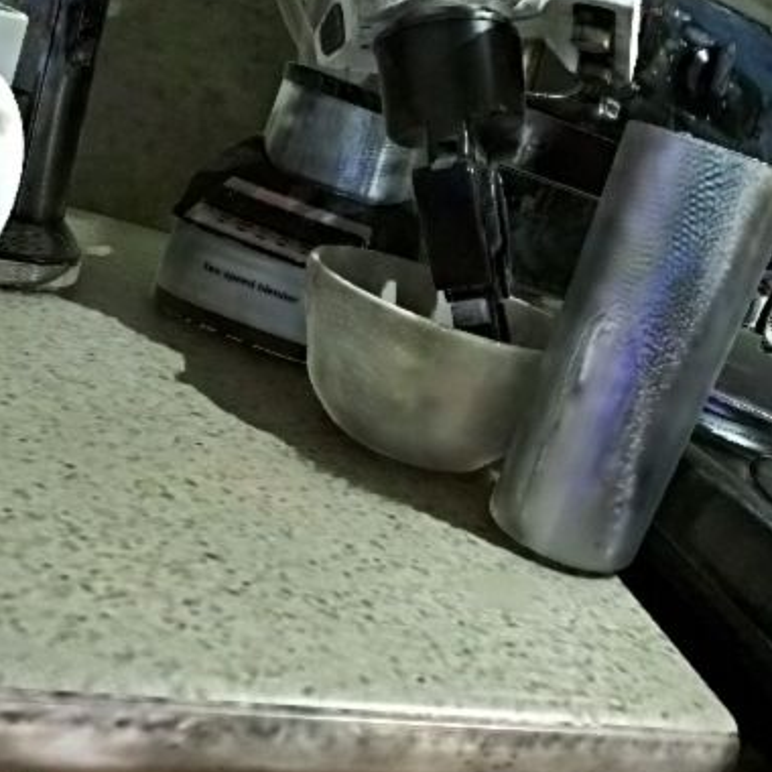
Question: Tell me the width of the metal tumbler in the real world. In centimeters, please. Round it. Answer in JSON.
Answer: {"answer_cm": 7}

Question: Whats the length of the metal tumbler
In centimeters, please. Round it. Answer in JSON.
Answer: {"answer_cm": 19}

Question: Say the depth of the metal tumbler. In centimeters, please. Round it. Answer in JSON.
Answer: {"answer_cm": 38}

